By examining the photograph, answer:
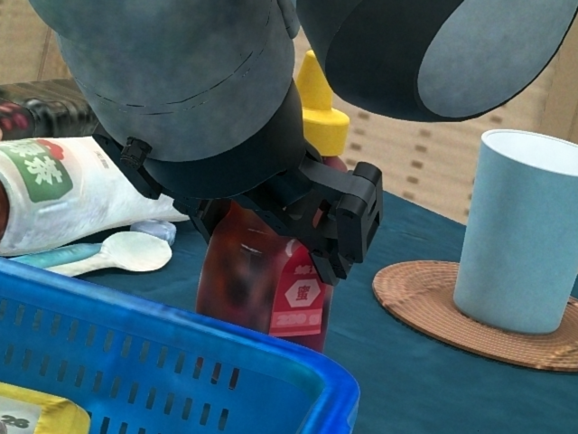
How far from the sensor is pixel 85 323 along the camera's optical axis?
2.663 ft

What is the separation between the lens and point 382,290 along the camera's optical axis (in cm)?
120.1

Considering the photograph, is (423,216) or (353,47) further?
(423,216)

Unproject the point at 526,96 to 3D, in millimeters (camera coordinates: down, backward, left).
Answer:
(-103, -1742, -204)

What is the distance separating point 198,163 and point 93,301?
7.4 centimetres

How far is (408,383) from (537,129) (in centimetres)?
70.3

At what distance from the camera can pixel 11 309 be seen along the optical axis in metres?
0.816

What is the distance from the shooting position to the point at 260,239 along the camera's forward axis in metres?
0.965

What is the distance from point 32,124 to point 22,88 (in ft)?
0.171

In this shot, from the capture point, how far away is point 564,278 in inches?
46.29

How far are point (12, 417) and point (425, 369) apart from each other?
38.7cm

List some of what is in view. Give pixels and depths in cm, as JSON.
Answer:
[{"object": "blue basket", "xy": [310, 387], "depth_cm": 79.1}, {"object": "cup", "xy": [500, 286], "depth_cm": 117.1}, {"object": "white spoon", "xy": [155, 255], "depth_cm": 117.2}, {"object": "brown woven coaster", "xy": [411, 291], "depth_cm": 121.1}]

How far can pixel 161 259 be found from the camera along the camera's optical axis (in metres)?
1.169

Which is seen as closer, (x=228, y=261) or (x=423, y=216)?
(x=228, y=261)

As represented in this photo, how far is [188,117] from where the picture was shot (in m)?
0.796

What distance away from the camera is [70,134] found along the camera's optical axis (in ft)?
4.020

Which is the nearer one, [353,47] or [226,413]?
[353,47]

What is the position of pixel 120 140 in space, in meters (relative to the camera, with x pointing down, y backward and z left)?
(-0.031, -0.831, 0.069)
